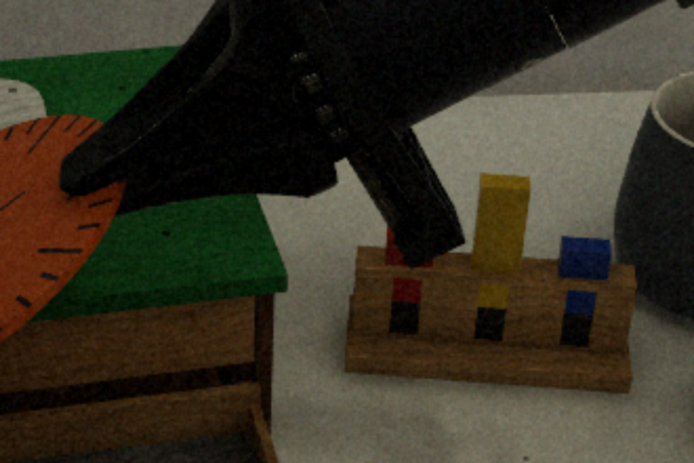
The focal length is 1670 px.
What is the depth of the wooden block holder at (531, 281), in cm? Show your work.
Physical span ≈ 11.6 cm
Edges: (355, 268), (636, 289)
Span in the image = √((636 − 355)² + (289 − 268)²) = 282 px
Distance from the camera = focal length × physical span / span in the image = 1670 × 11.6 / 282 = 68.7 cm
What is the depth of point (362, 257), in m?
0.699
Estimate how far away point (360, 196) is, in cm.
82.2
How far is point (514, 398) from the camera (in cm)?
69.8
